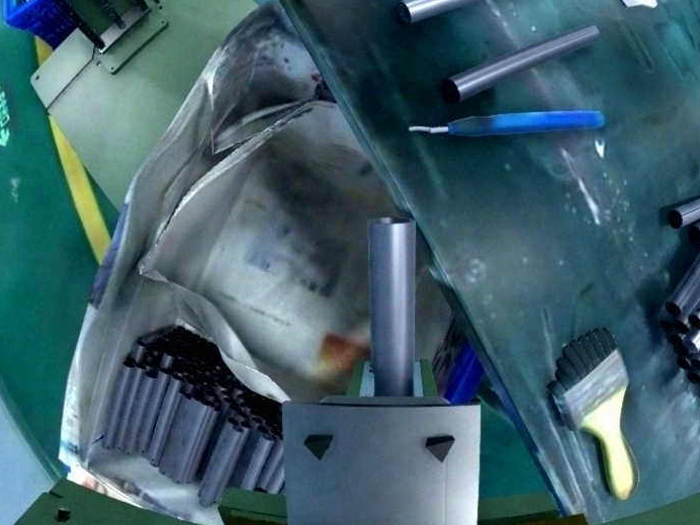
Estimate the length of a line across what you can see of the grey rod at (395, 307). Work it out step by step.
Actual size ~ 1.5 cm
Edge pixels: (369, 307), (414, 307)
Apparent size = 414 - 369 = 45 px
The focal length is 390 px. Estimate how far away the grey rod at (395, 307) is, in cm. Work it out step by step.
Distance = focal length * actual size / apparent size = 390 * 1.5 / 45 = 13.0 cm
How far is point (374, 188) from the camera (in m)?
0.66
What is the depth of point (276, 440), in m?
0.44
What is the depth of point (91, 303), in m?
0.34
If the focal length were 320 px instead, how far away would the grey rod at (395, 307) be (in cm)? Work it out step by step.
Distance = focal length * actual size / apparent size = 320 * 1.5 / 45 = 10.7 cm
